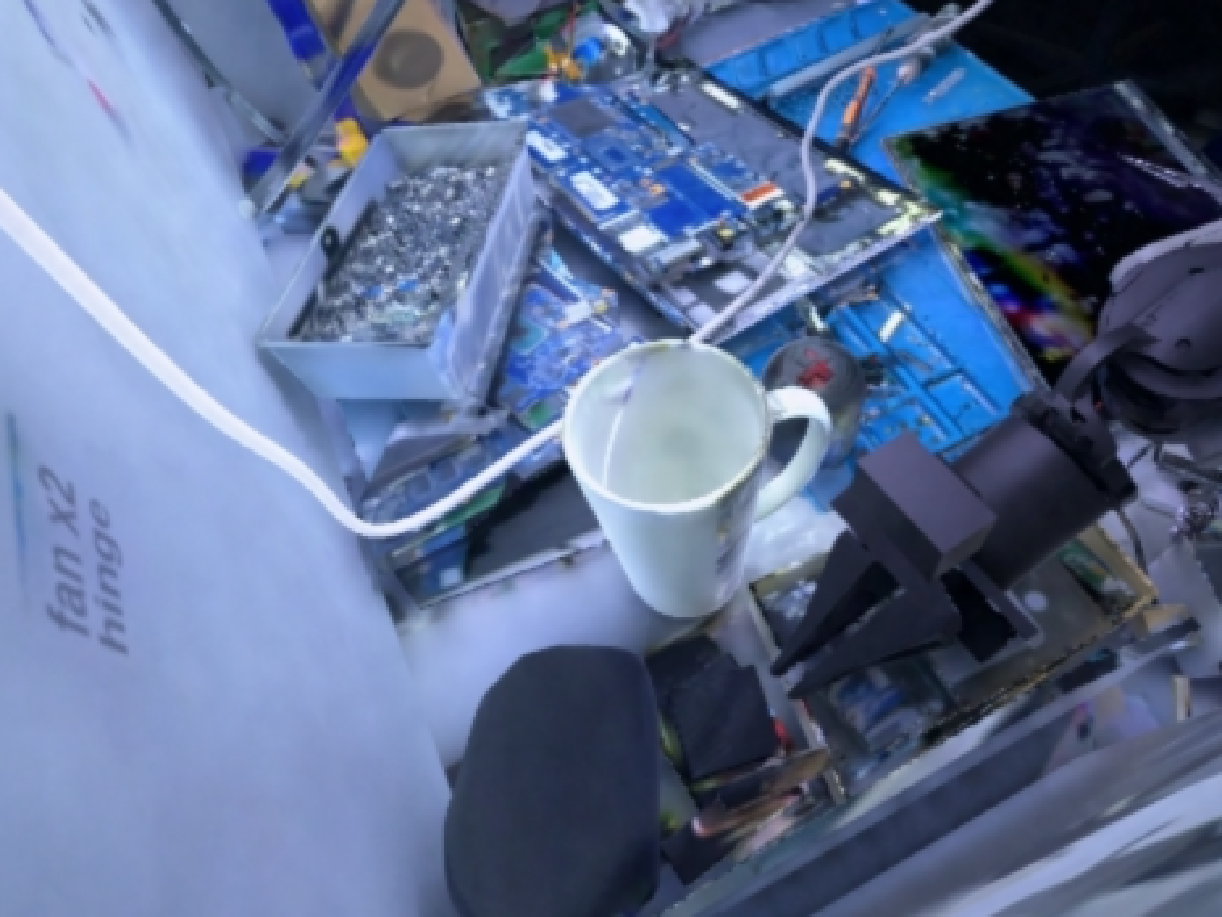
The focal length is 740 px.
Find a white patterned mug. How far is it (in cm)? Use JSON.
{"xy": [689, 461], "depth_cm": 40.4}
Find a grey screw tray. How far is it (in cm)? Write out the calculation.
Position in the image: (503, 216)
Edge pixels: (323, 222), (501, 288)
Span in the image = √((501 - 323)² + (288 - 222)²) = 190 px
Real span ≈ 12.3 cm
Distance from the camera = focal length × real span / span in the image = 740 × 12.3 / 190 = 47.9 cm
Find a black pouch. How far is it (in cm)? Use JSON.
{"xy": [519, 784], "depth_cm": 27.4}
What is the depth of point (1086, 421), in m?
0.281
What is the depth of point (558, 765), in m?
0.288
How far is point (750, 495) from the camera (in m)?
0.317
